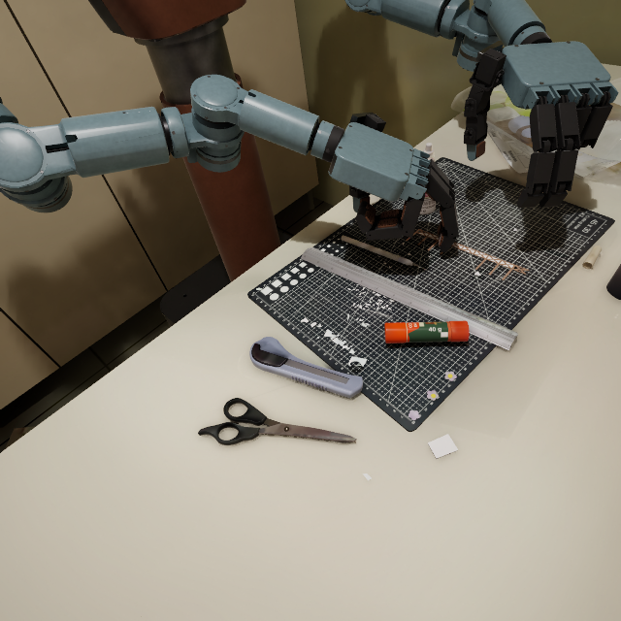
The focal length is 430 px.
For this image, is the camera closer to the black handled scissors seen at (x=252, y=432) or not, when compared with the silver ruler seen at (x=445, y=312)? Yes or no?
Yes
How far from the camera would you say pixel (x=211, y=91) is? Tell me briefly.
The depth of pixel (x=211, y=91) is 19.9 inches.
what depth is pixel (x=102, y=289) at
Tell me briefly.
The camera sees pixel (x=102, y=289) at a depth of 54.1 inches.
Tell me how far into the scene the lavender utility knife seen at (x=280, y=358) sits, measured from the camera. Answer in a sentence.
Looking through the camera, the lavender utility knife seen at (x=280, y=358) is about 20.2 inches away.
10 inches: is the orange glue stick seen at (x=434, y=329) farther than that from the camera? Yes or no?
Yes
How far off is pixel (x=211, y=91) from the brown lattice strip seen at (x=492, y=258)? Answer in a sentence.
Pixel (x=211, y=91) lies at a distance from the brown lattice strip seen at (x=492, y=258) of about 16.6 inches.
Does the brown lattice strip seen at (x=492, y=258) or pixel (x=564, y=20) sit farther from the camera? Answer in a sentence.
Comparing how far the brown lattice strip seen at (x=492, y=258) and pixel (x=564, y=20) are from the camera, the farther is pixel (x=564, y=20).
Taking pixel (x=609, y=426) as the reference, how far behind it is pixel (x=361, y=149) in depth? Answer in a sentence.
The depth gap between pixel (x=609, y=426) and the farther pixel (x=361, y=149) is 3.0 inches.
